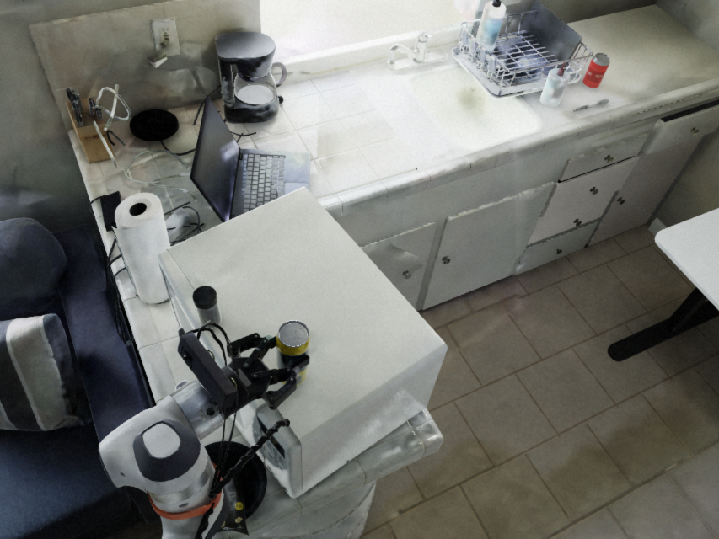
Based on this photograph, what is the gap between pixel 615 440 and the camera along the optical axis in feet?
8.138

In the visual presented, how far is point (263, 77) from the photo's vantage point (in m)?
1.971

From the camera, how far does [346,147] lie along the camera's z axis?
2.030 m

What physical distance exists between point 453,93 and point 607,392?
139.2 cm

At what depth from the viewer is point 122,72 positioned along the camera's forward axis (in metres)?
1.904

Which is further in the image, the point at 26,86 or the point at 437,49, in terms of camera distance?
the point at 437,49

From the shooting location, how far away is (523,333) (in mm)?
2753

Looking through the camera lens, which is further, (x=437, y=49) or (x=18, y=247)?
(x=437, y=49)

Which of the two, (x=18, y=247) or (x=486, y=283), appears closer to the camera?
(x=18, y=247)

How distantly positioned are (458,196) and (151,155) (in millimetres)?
1018

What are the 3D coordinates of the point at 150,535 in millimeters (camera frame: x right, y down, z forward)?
(-712, 906, 2142)

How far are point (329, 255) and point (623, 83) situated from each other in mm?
1626

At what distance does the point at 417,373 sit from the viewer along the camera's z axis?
1.241 metres

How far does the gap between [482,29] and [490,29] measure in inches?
1.29

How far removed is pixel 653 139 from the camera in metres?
2.446

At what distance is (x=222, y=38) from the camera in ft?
6.314

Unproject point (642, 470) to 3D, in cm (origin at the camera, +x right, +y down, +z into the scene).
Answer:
(110.2, 78.2, 241.2)
